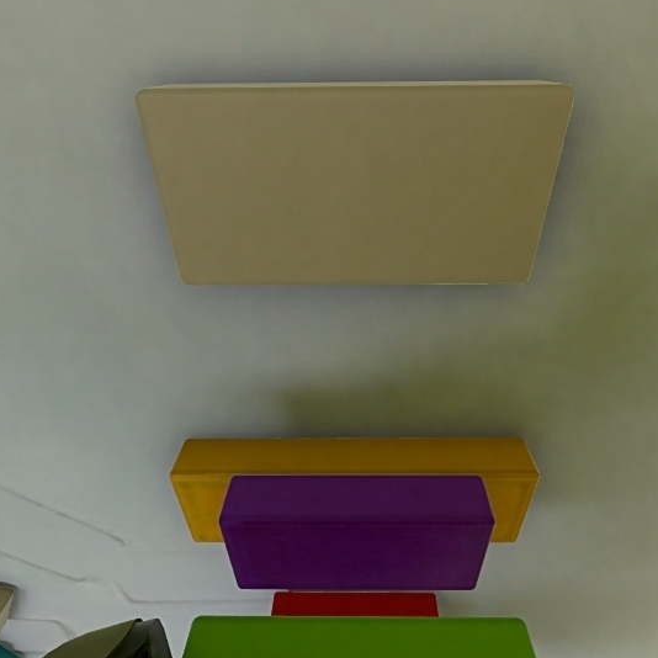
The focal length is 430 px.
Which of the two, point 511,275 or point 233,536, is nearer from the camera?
point 511,275

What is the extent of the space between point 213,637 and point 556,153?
0.095 m

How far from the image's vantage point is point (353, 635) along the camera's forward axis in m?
0.072

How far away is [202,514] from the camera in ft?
0.364

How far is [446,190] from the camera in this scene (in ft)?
0.209

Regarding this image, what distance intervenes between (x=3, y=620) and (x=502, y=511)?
0.187 meters

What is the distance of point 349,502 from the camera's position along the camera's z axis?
3.65 inches

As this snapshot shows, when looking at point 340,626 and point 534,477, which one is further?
point 534,477

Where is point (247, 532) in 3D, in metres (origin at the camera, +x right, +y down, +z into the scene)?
(-0.018, 0.044, 0.092)

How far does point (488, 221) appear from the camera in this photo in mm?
66

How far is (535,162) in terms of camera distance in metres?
0.061

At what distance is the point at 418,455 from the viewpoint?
0.342ft

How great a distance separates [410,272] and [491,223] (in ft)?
0.047

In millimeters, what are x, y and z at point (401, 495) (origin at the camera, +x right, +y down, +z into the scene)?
(16, 37, 93)

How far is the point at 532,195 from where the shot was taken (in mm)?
63

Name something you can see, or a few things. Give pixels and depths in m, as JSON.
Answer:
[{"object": "beige block", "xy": [475, 150], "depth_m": 0.061}, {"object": "yellow-orange block", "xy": [499, 457], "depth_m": 0.102}, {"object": "purple block", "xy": [344, 530], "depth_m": 0.090}]

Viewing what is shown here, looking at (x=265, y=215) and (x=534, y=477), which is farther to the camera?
(x=534, y=477)

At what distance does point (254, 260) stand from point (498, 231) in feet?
0.129
